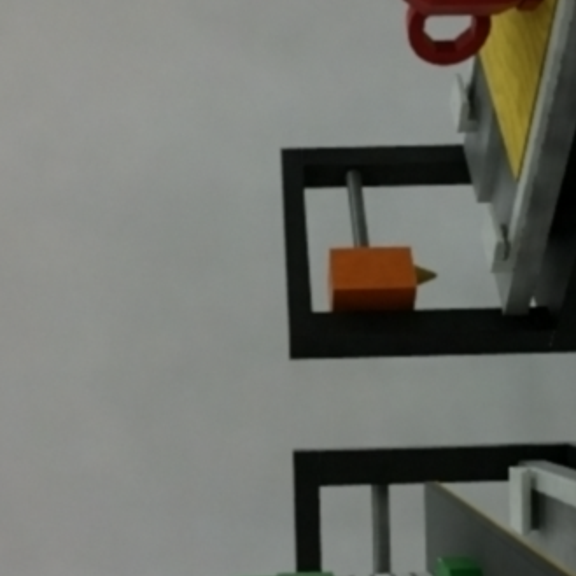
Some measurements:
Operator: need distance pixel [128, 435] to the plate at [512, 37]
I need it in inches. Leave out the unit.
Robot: 12.5
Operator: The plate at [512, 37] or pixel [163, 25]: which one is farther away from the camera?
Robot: pixel [163, 25]
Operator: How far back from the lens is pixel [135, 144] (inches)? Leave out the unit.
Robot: 26.0
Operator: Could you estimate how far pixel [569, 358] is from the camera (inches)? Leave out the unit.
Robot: 23.6
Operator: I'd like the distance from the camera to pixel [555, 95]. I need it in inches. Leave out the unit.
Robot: 13.2
